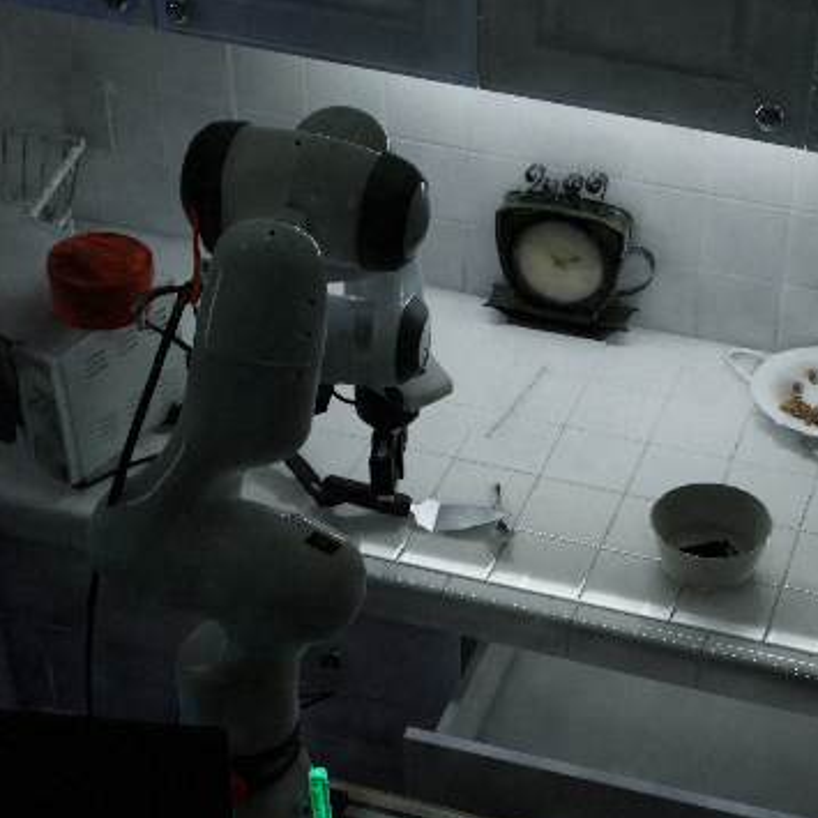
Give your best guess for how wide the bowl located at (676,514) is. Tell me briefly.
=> About 15 centimeters.
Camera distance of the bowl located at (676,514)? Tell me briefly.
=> About 236 centimeters from the camera.
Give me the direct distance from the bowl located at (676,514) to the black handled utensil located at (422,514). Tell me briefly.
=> Approximately 31 centimeters.
